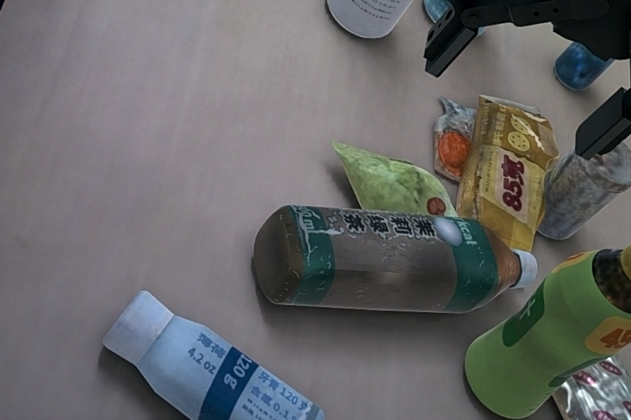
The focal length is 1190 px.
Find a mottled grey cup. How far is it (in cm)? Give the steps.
Location: (575, 210)
Edges: (545, 175), (590, 218)
Apparent size = sqrt((590 - 545)**2 + (218 - 175)**2) = 62 px
True size ~ 5.2 cm
Distance from the camera = focal length * true size / apparent size = 1190 * 5.2 / 62 = 99.8 cm
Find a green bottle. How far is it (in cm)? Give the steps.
Location: (600, 299)
Edges: (529, 298), (587, 367)
Apparent size = sqrt((587 - 529)**2 + (367 - 298)**2) = 90 px
True size ~ 6.0 cm
Distance from the camera = focal length * true size / apparent size = 1190 * 6.0 / 90 = 79.3 cm
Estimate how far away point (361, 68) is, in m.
1.03
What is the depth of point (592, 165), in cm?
94.9
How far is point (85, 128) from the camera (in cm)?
84.3
